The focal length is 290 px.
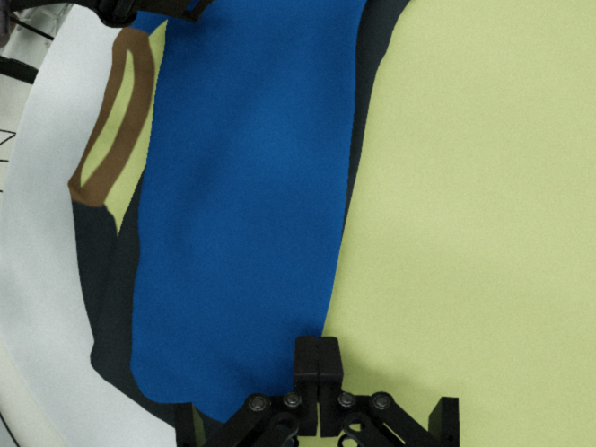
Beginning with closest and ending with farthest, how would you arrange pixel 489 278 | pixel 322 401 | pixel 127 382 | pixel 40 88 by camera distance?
1. pixel 322 401
2. pixel 489 278
3. pixel 127 382
4. pixel 40 88

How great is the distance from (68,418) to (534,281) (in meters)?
0.410

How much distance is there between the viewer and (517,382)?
0.087 m

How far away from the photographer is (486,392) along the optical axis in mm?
91

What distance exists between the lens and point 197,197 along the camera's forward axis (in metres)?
0.120

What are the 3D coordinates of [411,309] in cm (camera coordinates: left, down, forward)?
(-4.4, 3.4, 10.3)

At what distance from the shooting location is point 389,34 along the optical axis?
105 millimetres

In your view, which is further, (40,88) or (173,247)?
(40,88)

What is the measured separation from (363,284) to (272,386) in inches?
2.38

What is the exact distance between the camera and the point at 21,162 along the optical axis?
0.728 feet

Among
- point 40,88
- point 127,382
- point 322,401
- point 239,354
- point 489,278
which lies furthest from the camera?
point 40,88

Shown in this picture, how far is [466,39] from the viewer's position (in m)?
0.097

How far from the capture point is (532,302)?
0.088 metres

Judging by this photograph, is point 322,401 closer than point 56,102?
Yes

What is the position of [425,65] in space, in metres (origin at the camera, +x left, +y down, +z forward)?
(-0.055, -0.068, 0.103)

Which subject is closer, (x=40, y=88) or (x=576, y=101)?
(x=576, y=101)

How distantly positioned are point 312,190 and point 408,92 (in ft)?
0.191

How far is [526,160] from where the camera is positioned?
9.0cm

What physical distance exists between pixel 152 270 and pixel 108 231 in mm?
52

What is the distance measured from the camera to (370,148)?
110 mm

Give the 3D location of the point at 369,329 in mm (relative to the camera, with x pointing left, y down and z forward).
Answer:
(-29, 43, 108)

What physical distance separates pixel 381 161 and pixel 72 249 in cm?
22.1

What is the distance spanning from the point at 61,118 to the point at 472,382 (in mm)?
350
